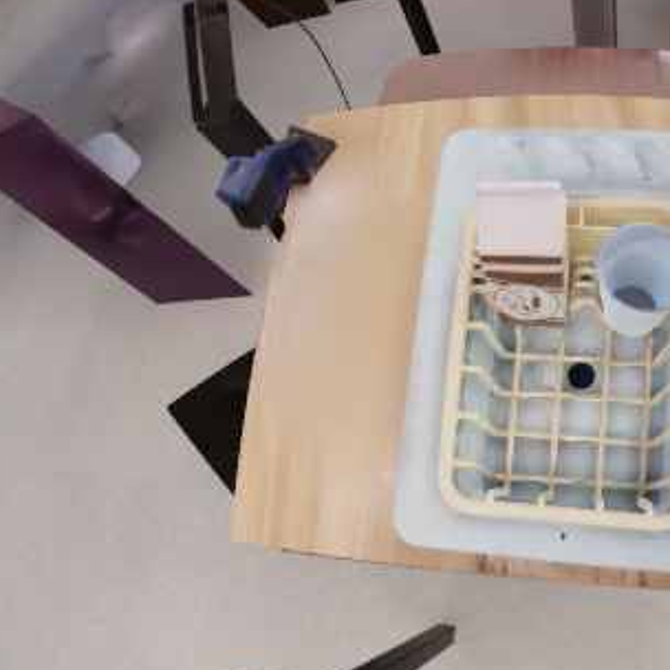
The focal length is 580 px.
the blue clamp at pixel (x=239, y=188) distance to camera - 17.7 in
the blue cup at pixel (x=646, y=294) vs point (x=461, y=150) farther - Point (x=461, y=150)
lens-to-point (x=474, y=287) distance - 12.5 in
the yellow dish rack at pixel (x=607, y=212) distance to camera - 12.1 in
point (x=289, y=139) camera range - 18.6 in
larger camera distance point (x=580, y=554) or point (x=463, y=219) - Point (x=463, y=219)
